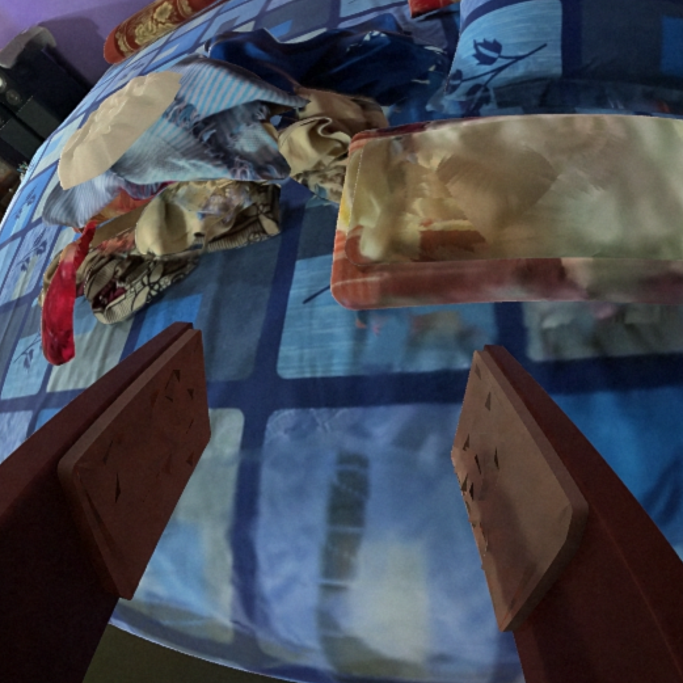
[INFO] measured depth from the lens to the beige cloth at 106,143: 15 inches
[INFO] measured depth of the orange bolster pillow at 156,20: 42 inches
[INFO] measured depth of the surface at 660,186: 9 inches
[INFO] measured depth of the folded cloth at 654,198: 8 inches
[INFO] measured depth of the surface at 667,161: 9 inches
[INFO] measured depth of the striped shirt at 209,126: 16 inches
